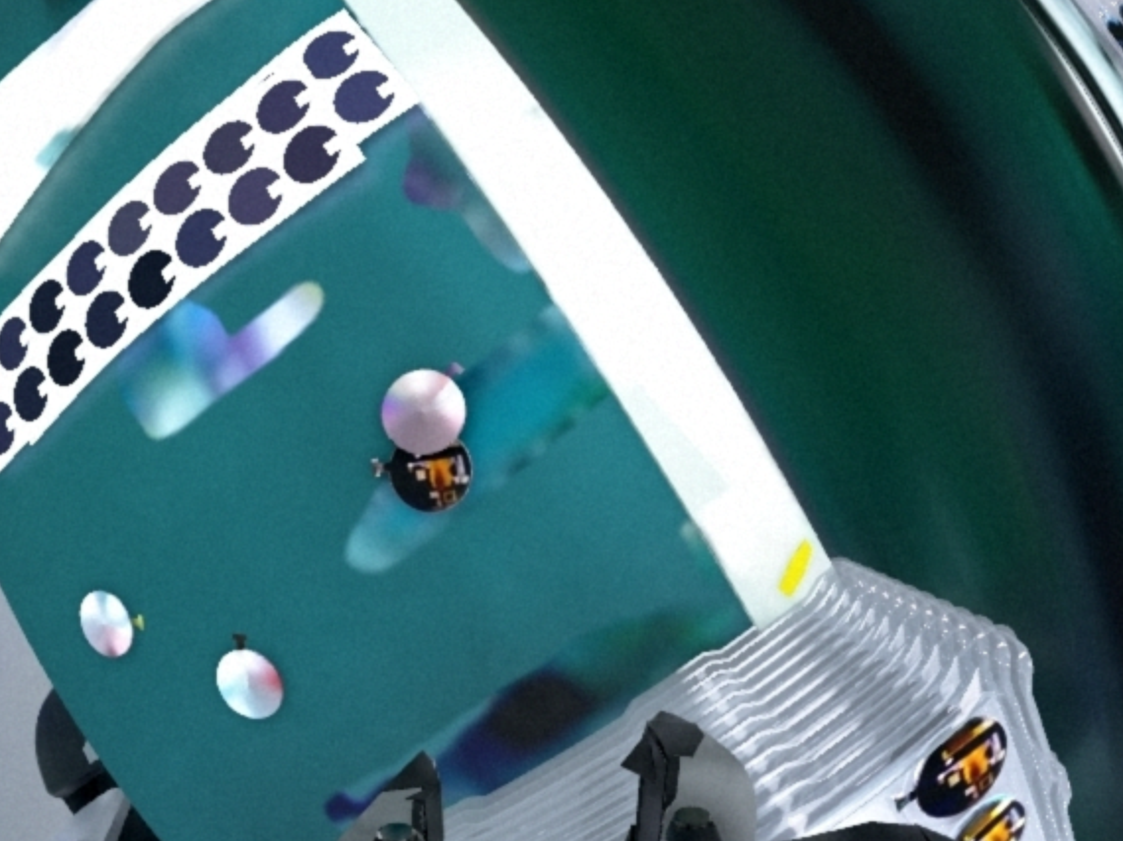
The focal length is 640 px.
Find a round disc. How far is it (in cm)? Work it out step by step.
Location: (414, 414)
Opposite edges: (423, 370), (423, 454)
Size in the image = 454 − 370 = 84 px
Actual size ≈ 4.5 cm
Distance = focal length × actual size ÷ size in the image = 640 × 4.5 ÷ 84 = 34.3 cm
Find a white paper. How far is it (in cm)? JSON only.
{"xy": [56, 113], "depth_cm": 32.2}
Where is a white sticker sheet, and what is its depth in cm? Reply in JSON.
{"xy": [259, 134], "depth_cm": 32.9}
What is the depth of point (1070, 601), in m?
0.347
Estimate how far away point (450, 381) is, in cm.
33.4
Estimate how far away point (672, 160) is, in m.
0.338
